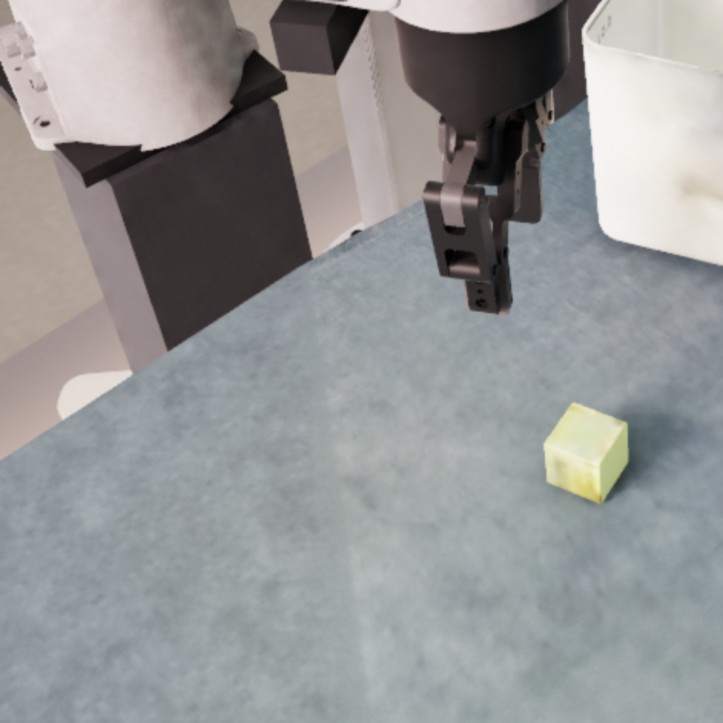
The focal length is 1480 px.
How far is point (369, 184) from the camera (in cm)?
140.8
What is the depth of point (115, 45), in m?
1.026
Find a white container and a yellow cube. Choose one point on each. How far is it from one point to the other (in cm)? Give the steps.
White container: at (711, 152), depth ≈ 87.5 cm
Yellow cube: at (570, 461), depth ≈ 81.0 cm
Difference across the image ≈ 19.5 cm
Depth difference = 87.5 - 81.0 = 6.5 cm
Total distance = √(difference across the image² + depth difference²) = √(19.5² + 6.5²) = 20.6 cm
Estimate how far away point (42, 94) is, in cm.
111.9
